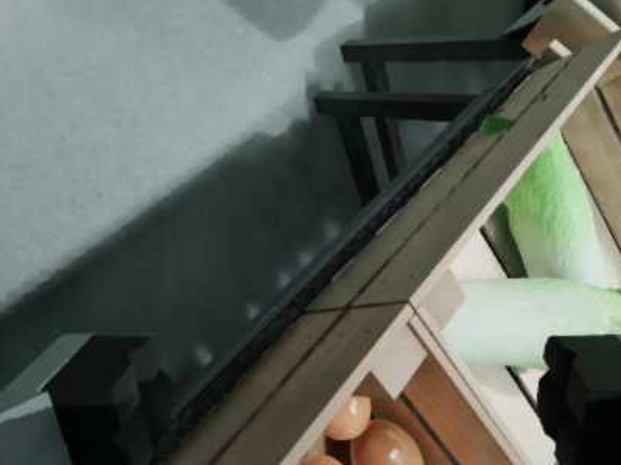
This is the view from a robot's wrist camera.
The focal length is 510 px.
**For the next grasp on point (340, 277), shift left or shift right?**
Left, I think.

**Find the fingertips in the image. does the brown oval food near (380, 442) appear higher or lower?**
In the image, the brown oval food near (380, 442) appears lower than the fingertips.

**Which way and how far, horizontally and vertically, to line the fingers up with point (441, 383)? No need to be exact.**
Slide 0.05 m to the right and 0.14 m down.

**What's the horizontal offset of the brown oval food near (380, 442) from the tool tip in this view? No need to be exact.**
About 0.01 m to the right.

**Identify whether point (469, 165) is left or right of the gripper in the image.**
Right!

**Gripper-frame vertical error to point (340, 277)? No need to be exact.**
The up/down move of the end effector in its own frame that lines it up with point (340, 277) is 0.12 m down.

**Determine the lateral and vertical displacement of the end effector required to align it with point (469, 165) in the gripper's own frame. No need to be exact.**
In the gripper's frame, pointing the fingers straight at point (469, 165) calls for a shift of 0.09 m to the right and 0.05 m down.

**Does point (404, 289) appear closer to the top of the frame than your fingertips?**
Yes.

